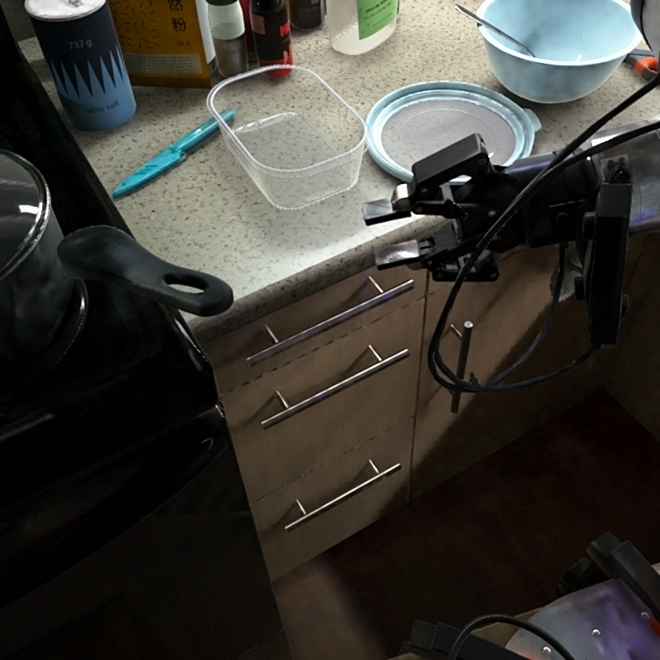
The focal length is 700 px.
In camera coordinates, the blue salt can at pixel (97, 100) has a depth of 806 mm.
The spice jar at pixel (229, 50) lies at a distance from the clear rectangular container at pixel (302, 156) of about 193 mm.
By my estimate, the spice jar at pixel (229, 50) is 863 mm from the camera.
The drawer at pixel (297, 514) is more remote from the camera than the clear rectangular container at pixel (302, 156) by 325 mm.
